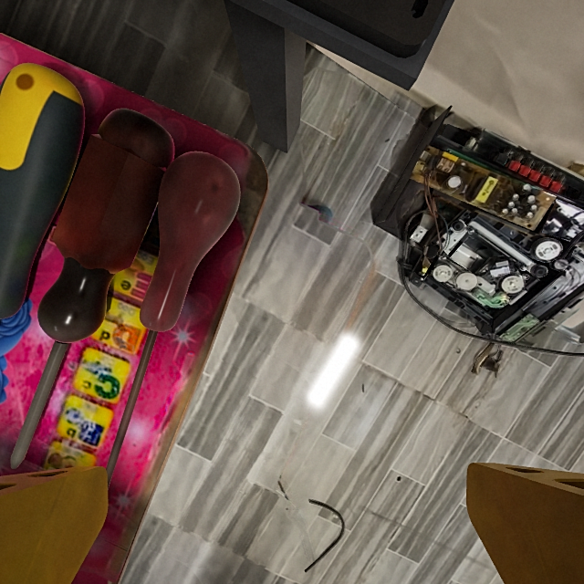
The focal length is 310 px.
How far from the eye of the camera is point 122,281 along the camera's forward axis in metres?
0.178

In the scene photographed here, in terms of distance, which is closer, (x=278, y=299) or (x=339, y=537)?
(x=278, y=299)

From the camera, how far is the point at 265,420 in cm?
51.2

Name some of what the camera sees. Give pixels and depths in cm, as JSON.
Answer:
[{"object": "open black disc player", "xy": [534, 223], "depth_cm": 37.4}, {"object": "reddish-brown handled screwdriver", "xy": [129, 148], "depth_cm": 13.8}]

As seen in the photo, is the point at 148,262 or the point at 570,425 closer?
the point at 148,262

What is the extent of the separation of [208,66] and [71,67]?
344mm

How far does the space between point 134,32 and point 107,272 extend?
18.37 inches

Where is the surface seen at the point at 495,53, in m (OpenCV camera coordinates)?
(0.202, -0.236, 0.312)

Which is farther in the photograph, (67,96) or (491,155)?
(491,155)

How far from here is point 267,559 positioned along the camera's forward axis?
54.6cm

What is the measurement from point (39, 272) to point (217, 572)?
623 millimetres

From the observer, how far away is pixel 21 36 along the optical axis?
1.430 feet

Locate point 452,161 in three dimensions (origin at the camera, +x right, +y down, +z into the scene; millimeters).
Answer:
(197, -161, 387)

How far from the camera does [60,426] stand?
18.9cm

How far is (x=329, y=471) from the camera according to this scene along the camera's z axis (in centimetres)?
52.5

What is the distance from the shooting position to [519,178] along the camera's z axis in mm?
400

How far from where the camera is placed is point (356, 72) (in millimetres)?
436

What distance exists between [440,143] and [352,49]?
11.72 inches
